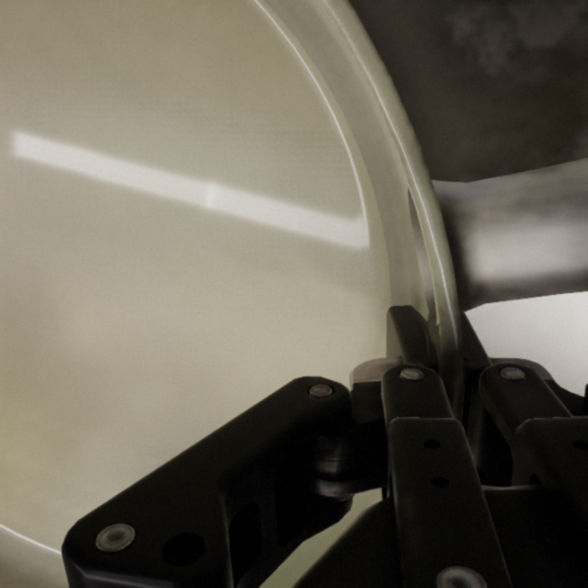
The estimated depth of the point at (27,315) from the camera is 223 millimeters.
Between the point at (255,538) and the point at (39,569), the lens is nearest to the point at (255,538).
The point at (564,106) lies at roughly 185 millimeters from the camera.
Between the point at (130,374) and the point at (437,560), the lens is nearest to the point at (437,560).
From the viewpoint of this photo, the point at (250,265) is 190 millimeters away.
The distance separating the point at (564,106) and the point at (39,569) is roughly 267 millimeters.
